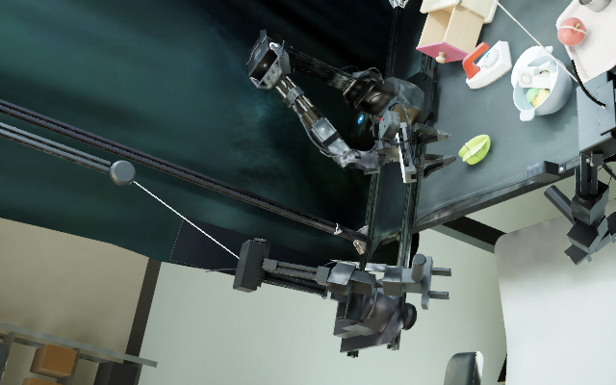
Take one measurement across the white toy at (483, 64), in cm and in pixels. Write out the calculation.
Physical size ≈ 10.7 cm
Edge pixels: (464, 68), (511, 60)
Size in pixels = sqrt((511 - 464)^2 + (68 - 60)^2) = 48 px
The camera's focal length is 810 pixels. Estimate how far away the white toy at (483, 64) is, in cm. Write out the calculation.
Depth = focal length * physical size / size in pixels = 810 * 10.7 / 48 = 180.6 cm
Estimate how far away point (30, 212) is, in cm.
165.6
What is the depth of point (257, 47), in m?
1.83
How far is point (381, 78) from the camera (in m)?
1.96
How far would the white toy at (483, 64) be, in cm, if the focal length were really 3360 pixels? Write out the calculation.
Depth = focal length * physical size / size in pixels = 3360 * 10.7 / 48 = 749.0 cm
